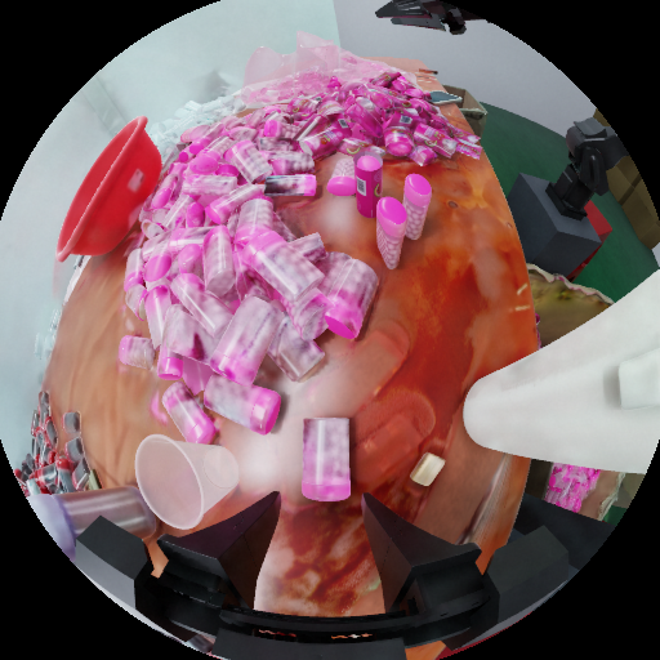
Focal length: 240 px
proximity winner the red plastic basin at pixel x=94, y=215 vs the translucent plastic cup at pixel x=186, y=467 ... the translucent plastic cup
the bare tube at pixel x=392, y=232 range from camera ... 17.1 cm
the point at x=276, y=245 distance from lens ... 17.6 cm
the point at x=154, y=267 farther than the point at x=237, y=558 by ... 13.0 cm
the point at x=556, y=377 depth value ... 6.6 cm
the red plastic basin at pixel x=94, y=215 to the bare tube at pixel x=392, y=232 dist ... 42.8 cm
